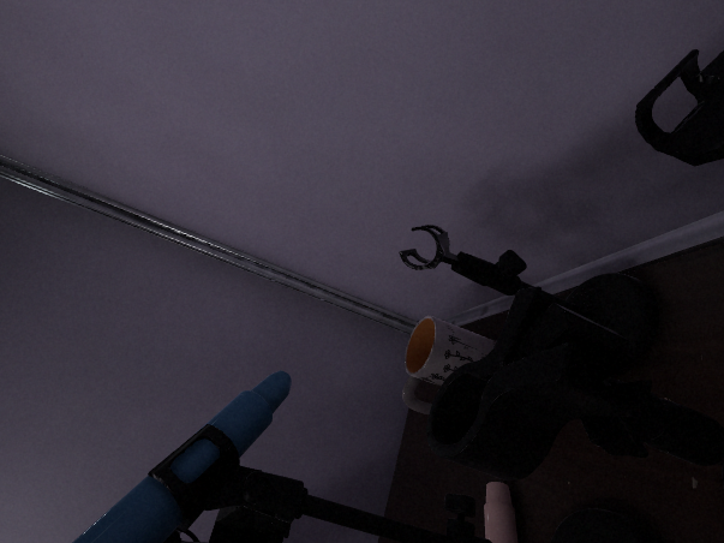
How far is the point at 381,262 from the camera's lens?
0.666 meters

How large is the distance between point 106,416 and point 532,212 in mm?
739

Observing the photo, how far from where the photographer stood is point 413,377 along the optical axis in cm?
54.5

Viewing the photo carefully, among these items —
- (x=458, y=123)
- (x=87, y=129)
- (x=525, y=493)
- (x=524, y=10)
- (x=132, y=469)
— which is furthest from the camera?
(x=132, y=469)

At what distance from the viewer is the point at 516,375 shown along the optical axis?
0.543ft

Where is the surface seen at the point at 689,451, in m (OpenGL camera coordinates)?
(0.152, -0.083, -0.186)

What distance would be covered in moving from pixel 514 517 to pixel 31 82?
766 millimetres

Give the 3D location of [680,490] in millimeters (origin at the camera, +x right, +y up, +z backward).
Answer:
(238, -165, -300)

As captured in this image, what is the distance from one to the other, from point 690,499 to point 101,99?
700 mm

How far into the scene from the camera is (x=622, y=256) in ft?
1.474

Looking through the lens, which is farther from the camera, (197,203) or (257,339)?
(257,339)

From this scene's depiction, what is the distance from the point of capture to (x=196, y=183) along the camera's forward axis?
601mm

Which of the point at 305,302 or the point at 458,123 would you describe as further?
the point at 305,302

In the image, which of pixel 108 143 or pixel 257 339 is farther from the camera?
pixel 257 339

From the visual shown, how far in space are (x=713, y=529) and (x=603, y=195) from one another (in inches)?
10.80

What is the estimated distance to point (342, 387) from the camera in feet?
2.666

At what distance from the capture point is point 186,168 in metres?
0.570

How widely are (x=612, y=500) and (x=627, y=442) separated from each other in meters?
0.246

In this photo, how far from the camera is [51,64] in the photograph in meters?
0.445

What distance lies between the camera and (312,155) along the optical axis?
1.506 feet

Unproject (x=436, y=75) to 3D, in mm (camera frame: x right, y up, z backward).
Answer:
(60, 159, -320)

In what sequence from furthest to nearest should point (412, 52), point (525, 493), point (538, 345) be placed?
point (525, 493)
point (412, 52)
point (538, 345)

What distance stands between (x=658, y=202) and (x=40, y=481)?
3.000ft
